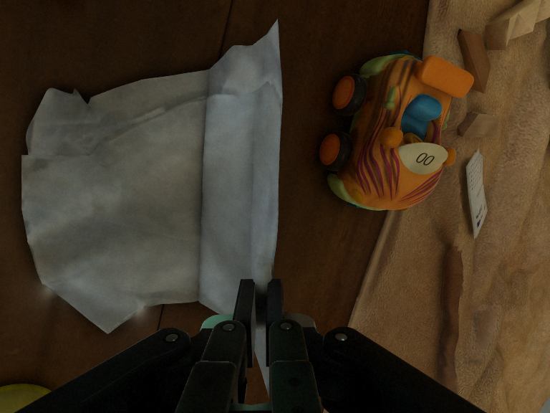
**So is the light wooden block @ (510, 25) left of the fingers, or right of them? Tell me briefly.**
I'm going with right.

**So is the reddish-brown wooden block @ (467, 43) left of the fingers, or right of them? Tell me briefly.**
I'm going with right.

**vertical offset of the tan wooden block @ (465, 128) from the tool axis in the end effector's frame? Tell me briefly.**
Move the gripper 80 mm up.

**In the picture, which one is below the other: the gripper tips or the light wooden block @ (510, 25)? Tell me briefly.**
The gripper tips appear below the light wooden block @ (510, 25) in the picture.

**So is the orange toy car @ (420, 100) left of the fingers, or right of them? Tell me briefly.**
I'm going with right.

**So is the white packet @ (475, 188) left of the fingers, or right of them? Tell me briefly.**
I'm going with right.

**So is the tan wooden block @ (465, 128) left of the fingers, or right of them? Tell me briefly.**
I'm going with right.

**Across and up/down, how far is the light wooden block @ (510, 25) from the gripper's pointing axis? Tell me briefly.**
Move 213 mm right and 168 mm up.

